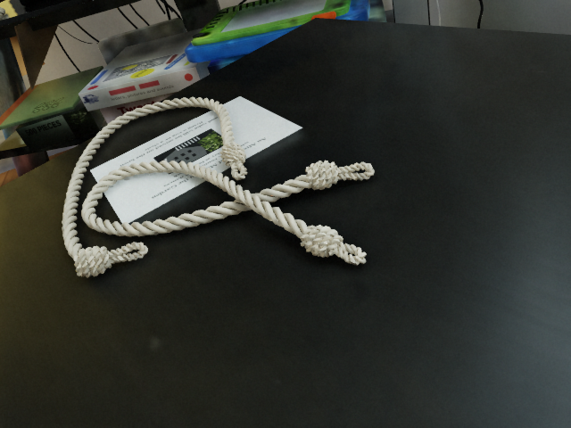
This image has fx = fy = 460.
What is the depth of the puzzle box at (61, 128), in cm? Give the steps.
Real size ≈ 5.9 cm
Edge pixels: (55, 114), (66, 140)
Apparent size = sqrt((66 - 55)^2 + (140 - 114)^2) = 28 px
Depth = focal length * real size / apparent size = 460 * 5.9 / 28 = 96.9 cm
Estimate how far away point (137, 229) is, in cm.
34.9
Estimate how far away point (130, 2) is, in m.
0.968
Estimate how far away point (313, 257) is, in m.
0.291
